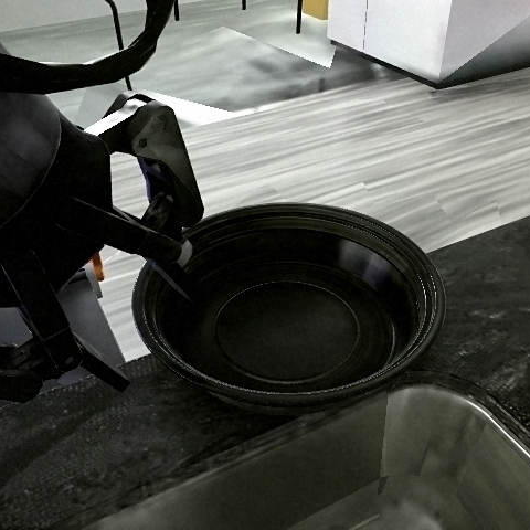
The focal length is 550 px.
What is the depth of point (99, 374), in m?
0.256
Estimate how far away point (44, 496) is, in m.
0.272
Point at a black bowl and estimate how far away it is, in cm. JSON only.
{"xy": [318, 285], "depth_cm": 39.0}
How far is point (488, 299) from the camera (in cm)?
37.1
